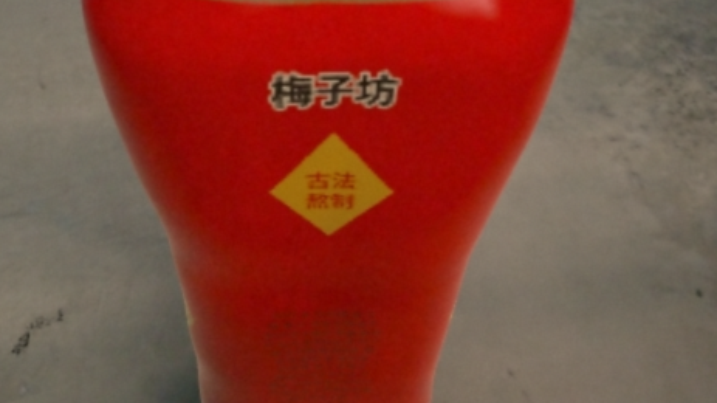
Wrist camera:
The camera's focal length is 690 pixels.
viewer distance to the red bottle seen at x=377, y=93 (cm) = 7.7
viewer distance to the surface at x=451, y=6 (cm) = 7.3
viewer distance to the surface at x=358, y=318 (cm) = 11.6
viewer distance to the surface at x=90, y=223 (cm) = 26.2
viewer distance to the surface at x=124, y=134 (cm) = 8.6
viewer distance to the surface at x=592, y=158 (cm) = 30.2
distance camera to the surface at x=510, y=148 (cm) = 8.8
